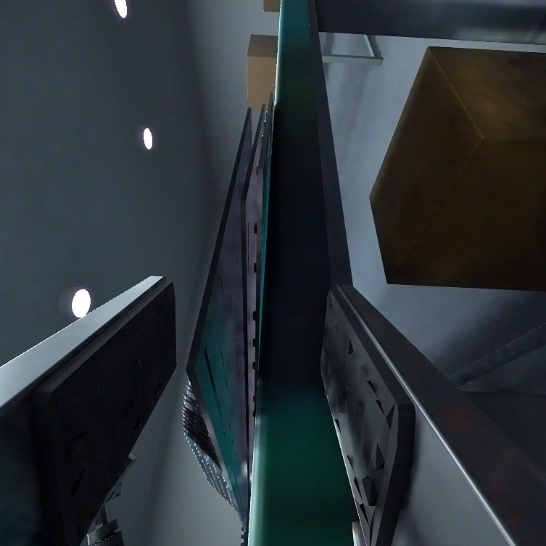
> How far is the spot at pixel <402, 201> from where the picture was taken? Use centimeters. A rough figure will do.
In camera coordinates, the spot at pixel <402, 201> has a depth of 65 cm.
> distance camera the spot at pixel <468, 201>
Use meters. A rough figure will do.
The spot at pixel <468, 201> lies at roughly 0.50 m from the camera.
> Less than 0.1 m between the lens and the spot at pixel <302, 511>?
Yes.
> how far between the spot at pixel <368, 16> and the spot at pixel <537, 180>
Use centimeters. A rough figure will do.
The actual distance between the spot at pixel <368, 16> and the spot at pixel <537, 180> is close to 40 cm.
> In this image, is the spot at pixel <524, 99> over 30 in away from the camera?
No.
